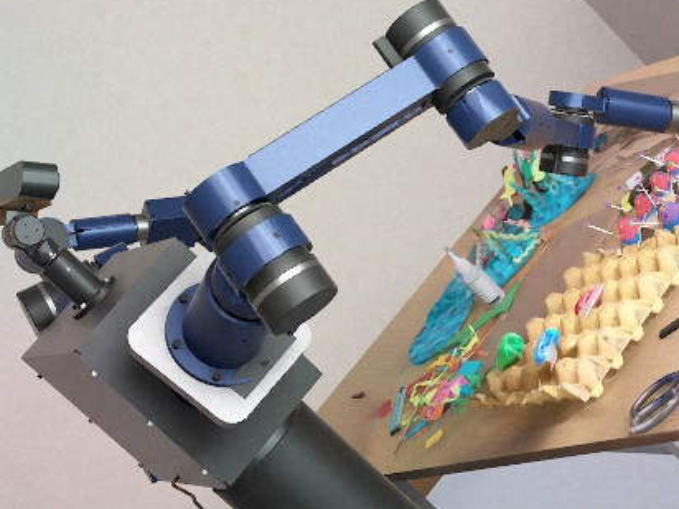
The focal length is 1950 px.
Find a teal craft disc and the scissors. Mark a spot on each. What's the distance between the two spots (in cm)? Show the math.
Teal craft disc: pixel (551, 211), depth ≈ 322.6 cm
Scissors: pixel (669, 396), depth ≈ 234.7 cm
Offset across the image ≈ 29.0 cm
Depth offset = 322.6 - 234.7 = 87.9 cm
Total distance = sqrt(offset across the image^2 + depth offset^2) = sqrt(29.0^2 + 87.9^2) = 92.6 cm
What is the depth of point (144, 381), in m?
2.248
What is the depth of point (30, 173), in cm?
226.9
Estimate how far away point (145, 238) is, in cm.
292.9
